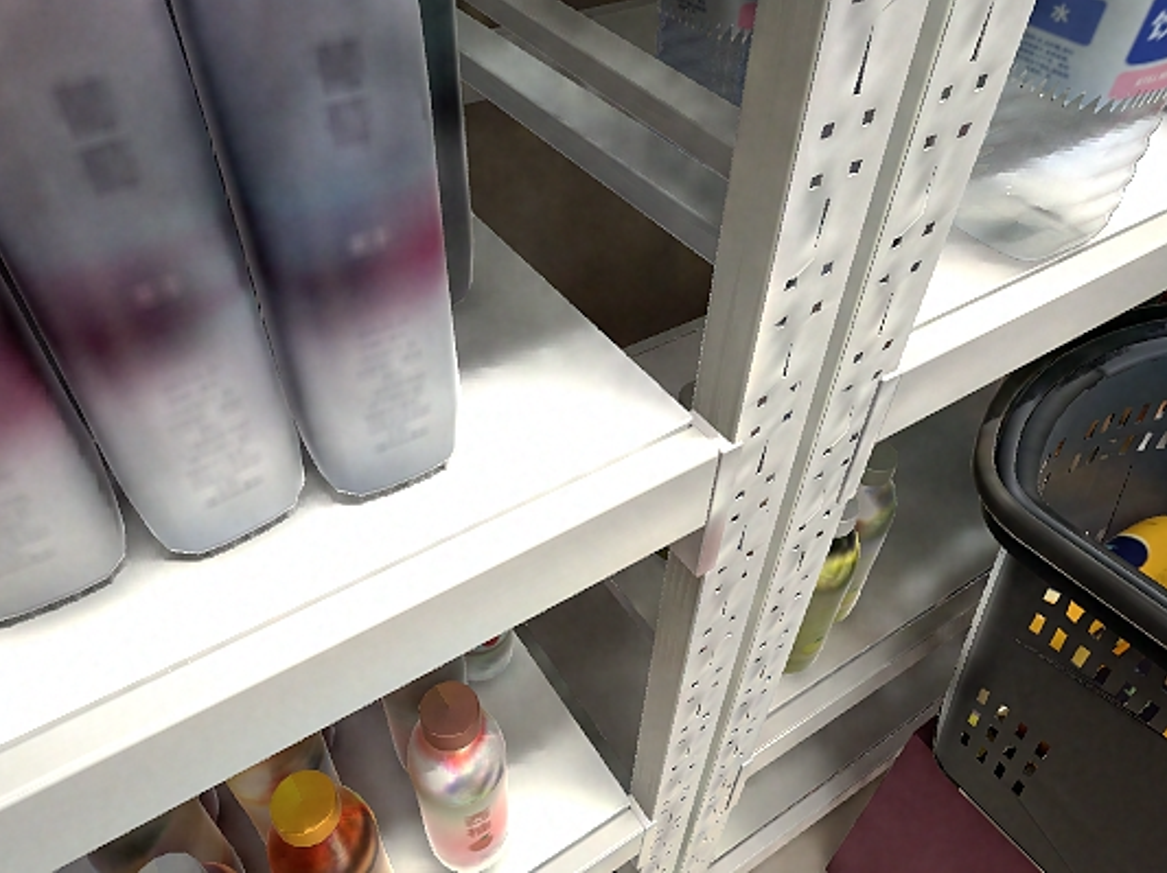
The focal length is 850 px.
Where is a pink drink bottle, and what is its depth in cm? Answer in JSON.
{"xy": [469, 825], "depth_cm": 56.8}
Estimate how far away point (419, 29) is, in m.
0.242
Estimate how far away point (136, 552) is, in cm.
32.6
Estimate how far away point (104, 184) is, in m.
0.221
